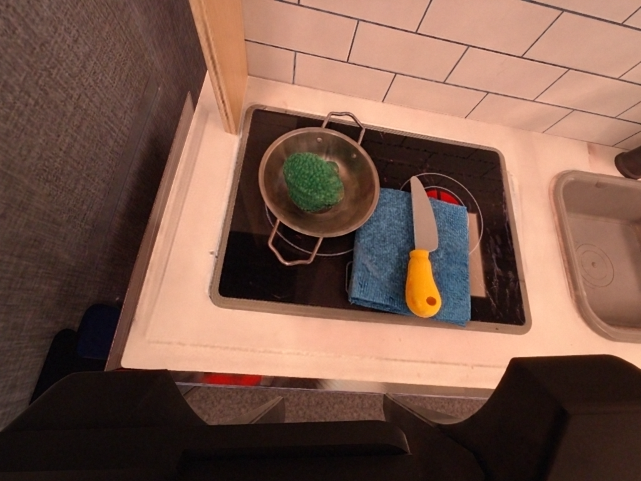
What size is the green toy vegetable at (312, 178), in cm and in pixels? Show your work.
Physical size ≈ 4.7 cm
Opposite edges: (306, 152), (320, 209)
Size in the image = √((320 - 306)² + (209 - 152)²) = 59 px
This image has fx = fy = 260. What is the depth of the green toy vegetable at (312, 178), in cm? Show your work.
Depth = focal length × physical size / size in the image = 260 × 4.7 / 59 = 20.7 cm
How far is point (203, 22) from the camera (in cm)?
15.6
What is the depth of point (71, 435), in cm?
3.6
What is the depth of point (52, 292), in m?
0.215
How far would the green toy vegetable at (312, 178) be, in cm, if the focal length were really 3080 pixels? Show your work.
Depth = focal length × physical size / size in the image = 3080 × 4.7 / 59 = 245.4 cm
